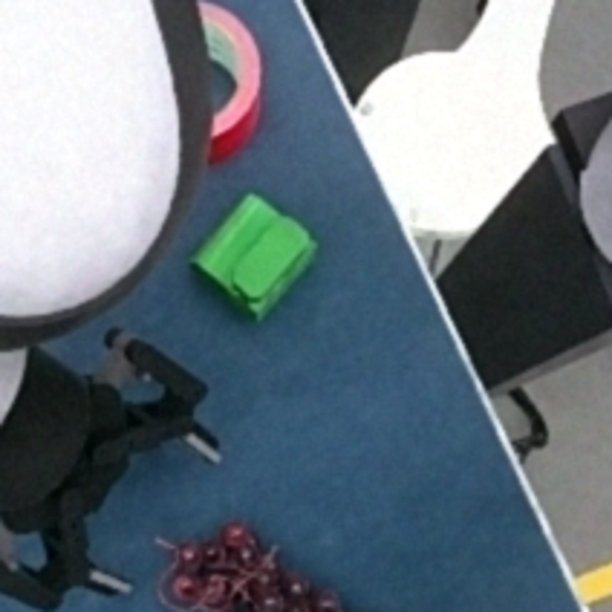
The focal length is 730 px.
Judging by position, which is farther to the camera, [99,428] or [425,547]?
[425,547]

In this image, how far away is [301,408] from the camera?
509mm

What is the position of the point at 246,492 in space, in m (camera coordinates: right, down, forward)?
(-0.042, 0.130, 0.489)

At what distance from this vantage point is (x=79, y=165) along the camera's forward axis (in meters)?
0.139

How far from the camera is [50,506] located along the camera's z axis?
32.6 centimetres

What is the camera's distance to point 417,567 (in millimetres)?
485

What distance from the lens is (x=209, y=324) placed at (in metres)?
0.520

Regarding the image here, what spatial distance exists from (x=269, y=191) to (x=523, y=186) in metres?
0.210

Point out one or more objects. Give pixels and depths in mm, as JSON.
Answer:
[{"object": "green toy block", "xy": [264, 255], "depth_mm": 494}]

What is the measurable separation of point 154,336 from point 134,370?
0.541 ft

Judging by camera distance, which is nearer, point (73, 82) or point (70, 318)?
point (73, 82)

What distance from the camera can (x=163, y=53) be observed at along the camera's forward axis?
15.1cm

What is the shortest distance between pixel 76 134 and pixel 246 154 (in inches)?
16.79

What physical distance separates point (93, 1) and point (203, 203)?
0.410 meters

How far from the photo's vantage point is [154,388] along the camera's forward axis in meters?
0.503

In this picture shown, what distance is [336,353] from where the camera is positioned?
522 mm

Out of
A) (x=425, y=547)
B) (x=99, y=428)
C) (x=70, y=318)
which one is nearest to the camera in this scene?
(x=70, y=318)

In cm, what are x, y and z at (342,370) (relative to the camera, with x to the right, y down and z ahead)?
(2.4, 4.9, 51.9)
